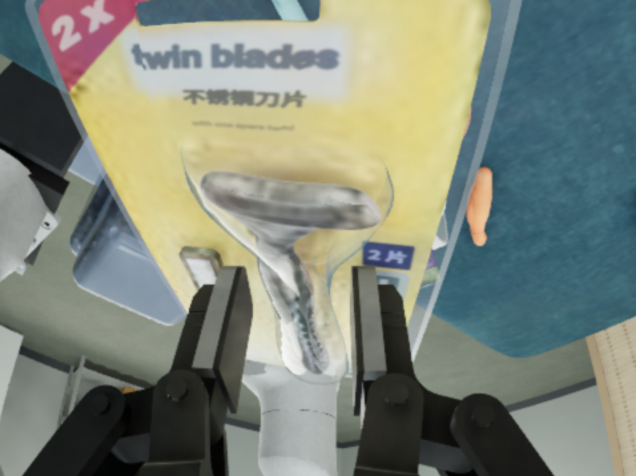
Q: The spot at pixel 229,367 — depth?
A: 0.10 m
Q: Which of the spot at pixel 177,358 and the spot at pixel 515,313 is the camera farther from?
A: the spot at pixel 515,313
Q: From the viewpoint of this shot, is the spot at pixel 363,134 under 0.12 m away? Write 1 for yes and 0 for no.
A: 1
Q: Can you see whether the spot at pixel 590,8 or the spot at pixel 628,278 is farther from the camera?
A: the spot at pixel 628,278
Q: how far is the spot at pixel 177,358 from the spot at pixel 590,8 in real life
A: 0.36 m
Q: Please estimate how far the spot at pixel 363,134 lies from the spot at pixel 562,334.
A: 0.78 m
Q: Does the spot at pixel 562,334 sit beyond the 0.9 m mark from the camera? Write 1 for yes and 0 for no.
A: 0
